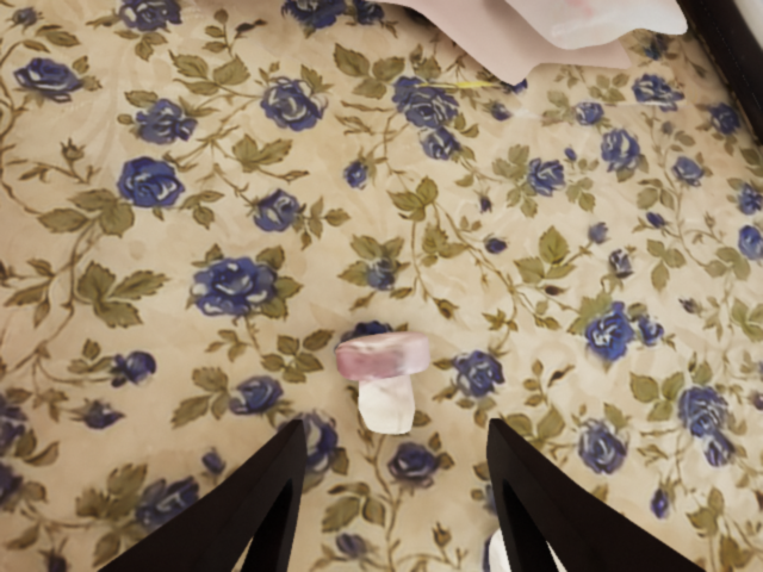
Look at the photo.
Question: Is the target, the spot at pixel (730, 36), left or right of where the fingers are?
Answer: Confirmed: right.

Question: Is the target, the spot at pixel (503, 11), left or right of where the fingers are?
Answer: Confirmed: right.

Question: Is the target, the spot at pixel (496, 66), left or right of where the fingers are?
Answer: Confirmed: right.

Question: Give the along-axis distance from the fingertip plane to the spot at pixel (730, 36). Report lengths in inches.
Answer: 6.7 inches.

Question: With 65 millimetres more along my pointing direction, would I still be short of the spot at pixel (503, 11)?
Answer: Yes

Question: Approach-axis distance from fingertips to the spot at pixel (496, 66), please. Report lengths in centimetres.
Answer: Approximately 12.2 centimetres.

